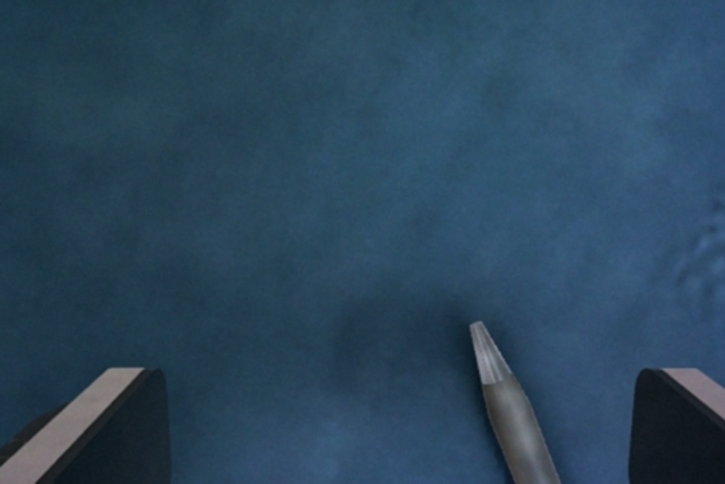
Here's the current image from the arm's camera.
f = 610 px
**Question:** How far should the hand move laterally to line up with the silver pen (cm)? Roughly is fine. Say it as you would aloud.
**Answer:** right three centimetres

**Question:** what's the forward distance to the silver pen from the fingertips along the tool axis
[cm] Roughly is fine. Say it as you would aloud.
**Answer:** four centimetres

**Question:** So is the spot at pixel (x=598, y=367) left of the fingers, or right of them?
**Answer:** right

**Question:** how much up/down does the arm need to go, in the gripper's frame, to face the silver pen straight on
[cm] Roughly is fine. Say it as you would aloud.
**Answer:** down three centimetres

